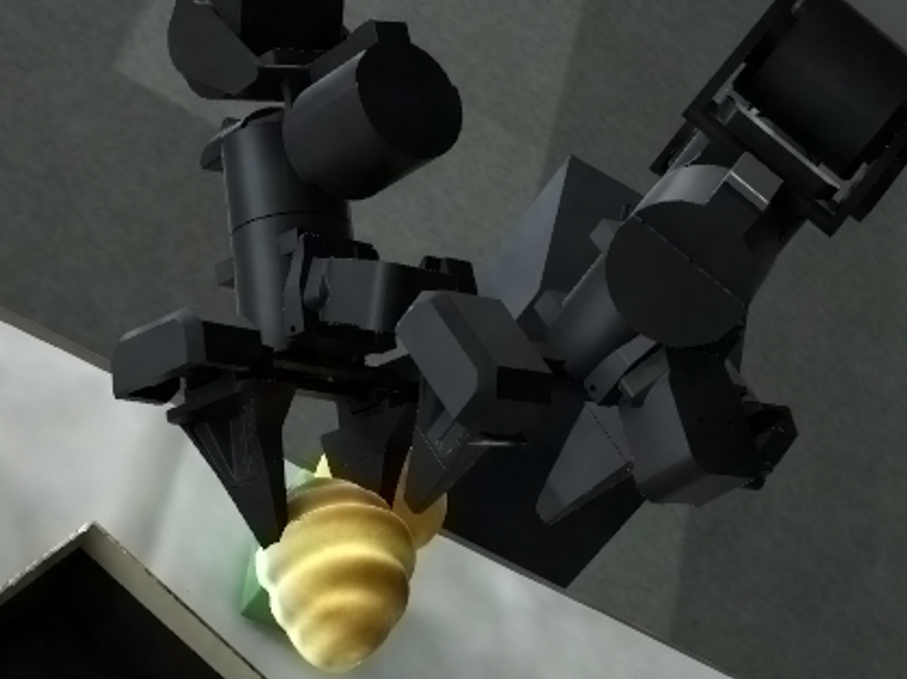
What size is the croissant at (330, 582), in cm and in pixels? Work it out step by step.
Physical span ≈ 7.9 cm
Opposite edges: (297, 649), (375, 493)
Apparent span = √((375 − 297)² + (649 − 493)²) = 174 px
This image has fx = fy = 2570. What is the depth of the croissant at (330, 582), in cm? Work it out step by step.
Distance from the camera = focal length × physical span / apparent span = 2570 × 7.9 / 174 = 116.7 cm
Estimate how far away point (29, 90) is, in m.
2.65
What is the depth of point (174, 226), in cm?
264.6
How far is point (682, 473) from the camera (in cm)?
103.7
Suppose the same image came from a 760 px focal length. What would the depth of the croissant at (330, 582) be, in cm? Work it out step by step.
Distance from the camera = focal length × physical span / apparent span = 760 × 7.9 / 174 = 34.5 cm
